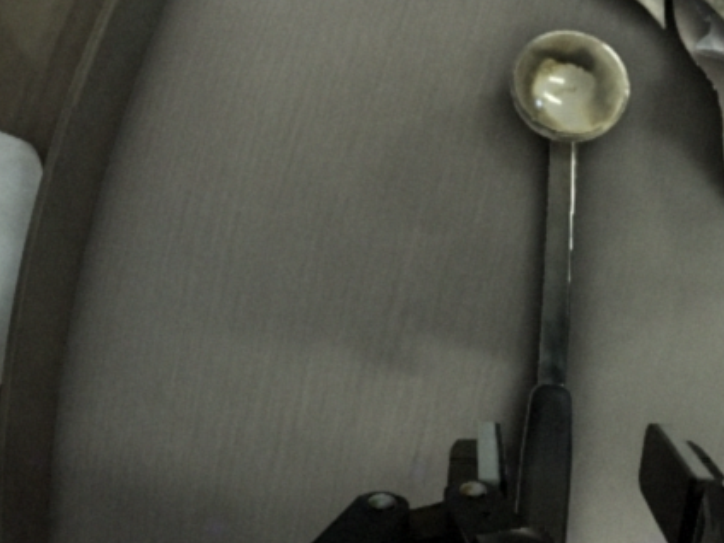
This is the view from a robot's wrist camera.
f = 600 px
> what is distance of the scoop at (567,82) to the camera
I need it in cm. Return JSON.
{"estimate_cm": 21.2}
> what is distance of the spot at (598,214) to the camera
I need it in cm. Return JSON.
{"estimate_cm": 20.8}
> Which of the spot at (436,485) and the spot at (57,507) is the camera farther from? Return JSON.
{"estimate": "spot at (57,507)"}
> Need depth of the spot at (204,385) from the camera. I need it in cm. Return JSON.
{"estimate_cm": 23.7}
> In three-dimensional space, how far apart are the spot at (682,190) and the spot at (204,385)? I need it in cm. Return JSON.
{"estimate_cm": 20.2}
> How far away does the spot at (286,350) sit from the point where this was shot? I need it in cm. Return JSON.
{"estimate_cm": 23.0}
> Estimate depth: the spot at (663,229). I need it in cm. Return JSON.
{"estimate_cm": 20.2}
